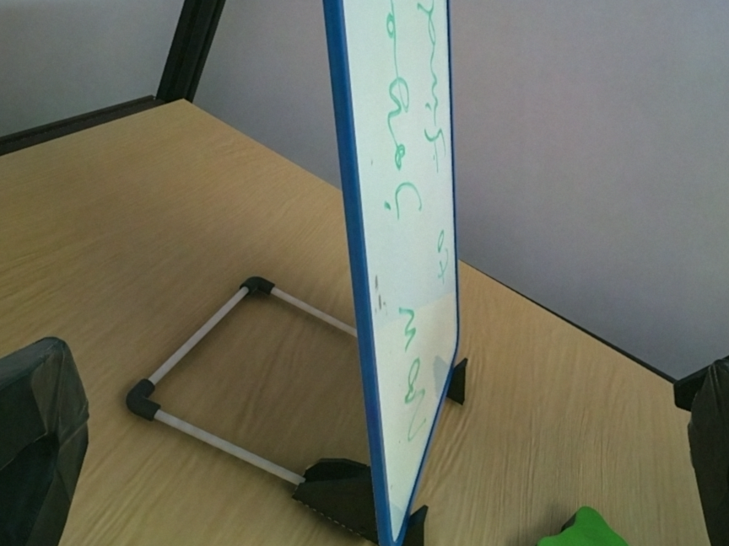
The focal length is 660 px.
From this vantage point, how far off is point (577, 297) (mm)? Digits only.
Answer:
702
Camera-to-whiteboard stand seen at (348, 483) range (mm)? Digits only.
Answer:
322
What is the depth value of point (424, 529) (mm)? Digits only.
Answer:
324
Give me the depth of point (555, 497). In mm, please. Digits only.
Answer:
425
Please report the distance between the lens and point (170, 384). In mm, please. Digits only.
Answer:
367
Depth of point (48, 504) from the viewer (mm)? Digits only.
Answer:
90
